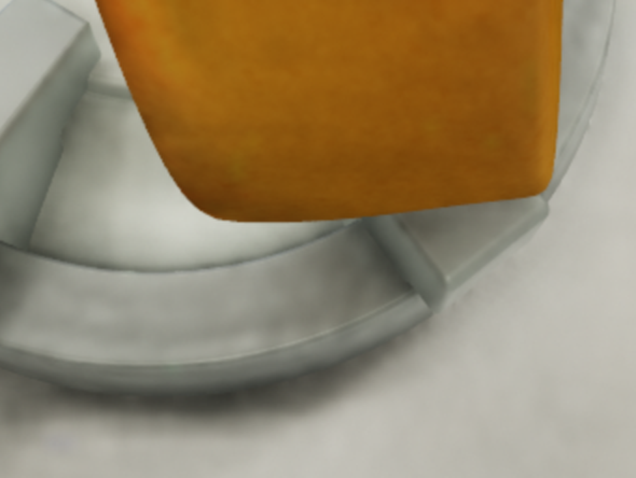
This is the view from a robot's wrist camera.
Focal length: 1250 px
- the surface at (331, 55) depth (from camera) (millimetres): 89
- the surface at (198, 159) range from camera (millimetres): 103
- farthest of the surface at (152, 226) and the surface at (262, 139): surface at (152, 226)
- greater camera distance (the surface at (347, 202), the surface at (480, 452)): surface at (480, 452)
